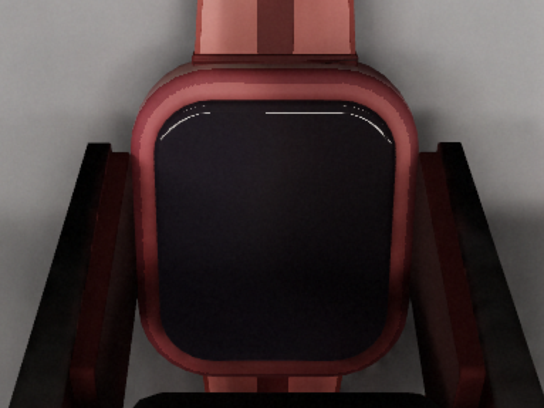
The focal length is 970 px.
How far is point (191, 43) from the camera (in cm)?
15.4
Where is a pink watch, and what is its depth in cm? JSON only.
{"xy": [303, 306], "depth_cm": 15.3}
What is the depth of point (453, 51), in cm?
15.5
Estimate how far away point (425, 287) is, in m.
0.140
